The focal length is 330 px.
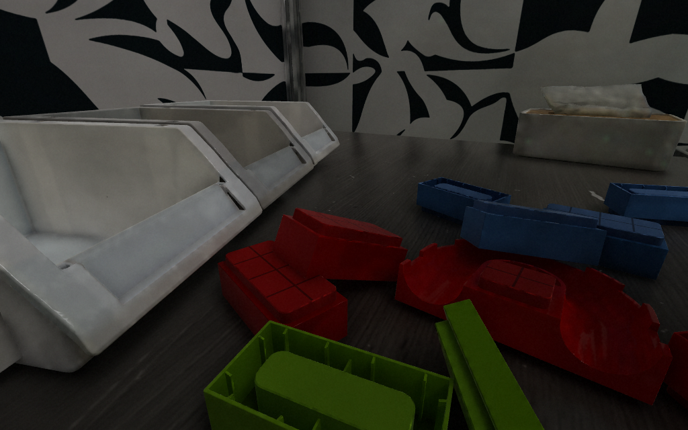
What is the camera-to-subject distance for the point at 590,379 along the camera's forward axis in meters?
0.118

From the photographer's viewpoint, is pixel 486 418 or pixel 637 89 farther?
pixel 637 89

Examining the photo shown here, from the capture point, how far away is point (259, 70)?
0.718 meters

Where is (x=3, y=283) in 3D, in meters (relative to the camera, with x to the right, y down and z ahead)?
(-0.112, 0.022, 0.108)

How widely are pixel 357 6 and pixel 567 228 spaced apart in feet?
2.273

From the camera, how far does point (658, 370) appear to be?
10.6cm

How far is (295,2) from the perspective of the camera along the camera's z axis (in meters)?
0.730

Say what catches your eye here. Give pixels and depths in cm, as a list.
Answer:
- white container (119, 218): 21.6 cm
- green toy brick (483, 402): 8.4 cm

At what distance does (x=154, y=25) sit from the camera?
1.669 feet

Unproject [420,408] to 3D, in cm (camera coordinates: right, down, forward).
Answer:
(2.3, 5.9, 10.0)

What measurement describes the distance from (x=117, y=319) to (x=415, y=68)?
2.311 ft

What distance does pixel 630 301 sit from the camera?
0.146 metres

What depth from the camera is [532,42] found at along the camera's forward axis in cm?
58.1

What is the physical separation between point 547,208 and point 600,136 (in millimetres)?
298

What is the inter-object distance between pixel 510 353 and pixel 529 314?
2.1cm

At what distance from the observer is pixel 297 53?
76.6cm

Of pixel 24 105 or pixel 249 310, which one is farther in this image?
pixel 24 105

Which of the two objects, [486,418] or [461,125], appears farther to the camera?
[461,125]
